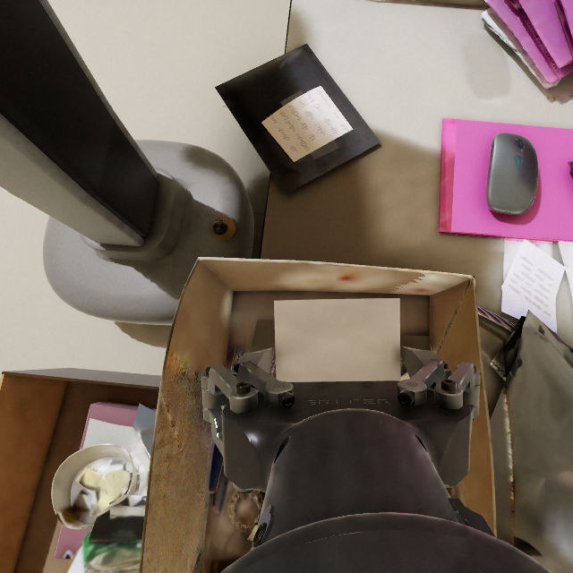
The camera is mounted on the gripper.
Sideways distance, fingertips to the flat black envelope @ (312,131)?
left: 2.4 cm

The dark grey computer mouse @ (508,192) closer than 10 cm to the fingertips?
no

How much must you move, and which ways, to put your fingers on the small white note?
right: 23.7 cm; up: 4.2 cm; forward: 12.8 cm

Which way, up or down in its own camera frame, should the end effector shift to point directly at the flat black envelope @ (312,131)?
up

how far forward must the claw go to be level with the flat black envelope @ (312,131)
roughly 17.2 cm

